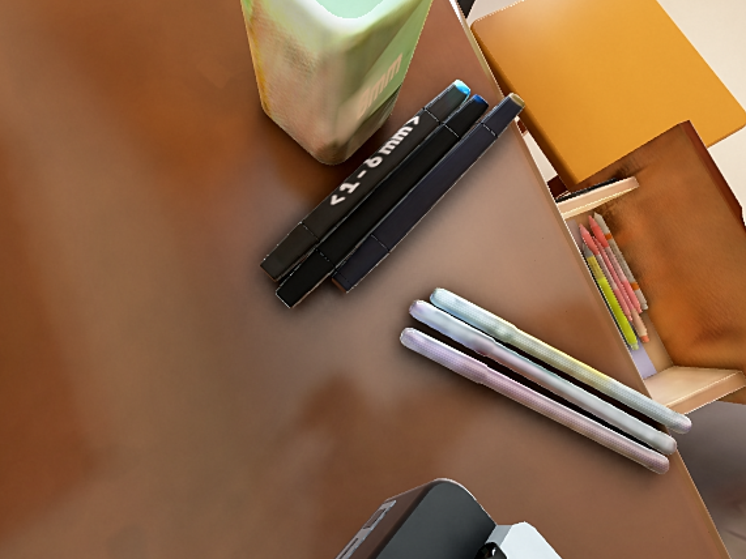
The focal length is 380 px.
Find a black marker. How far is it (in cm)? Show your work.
Location: (459, 167)
Endpoints: (338, 285), (472, 146)
Span in the image = √((472 − 338)² + (285 − 146)²) = 193 px
Real span ≈ 10.8 cm
Depth = focal length × real span / span in the image = 380 × 10.8 / 193 = 21.3 cm
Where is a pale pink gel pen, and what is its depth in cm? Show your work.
Location: (506, 387)
Endpoints: (486, 376), (668, 468)
Span in the image = √((668 − 486)² + (468 − 376)²) = 204 px
Real span ≈ 9.9 cm
Depth = focal length × real span / span in the image = 380 × 9.9 / 204 = 18.4 cm
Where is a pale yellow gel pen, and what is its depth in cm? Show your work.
Location: (639, 399)
Endpoints: (513, 336), (690, 429)
Span in the image = √((690 − 513)² + (429 − 336)²) = 200 px
Real span ≈ 9.9 cm
Depth = focal length × real span / span in the image = 380 × 9.9 / 200 = 18.8 cm
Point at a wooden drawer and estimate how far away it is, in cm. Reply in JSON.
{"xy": [673, 209], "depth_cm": 41.0}
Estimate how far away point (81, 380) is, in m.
0.188
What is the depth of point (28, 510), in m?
0.175
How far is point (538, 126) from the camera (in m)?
0.612
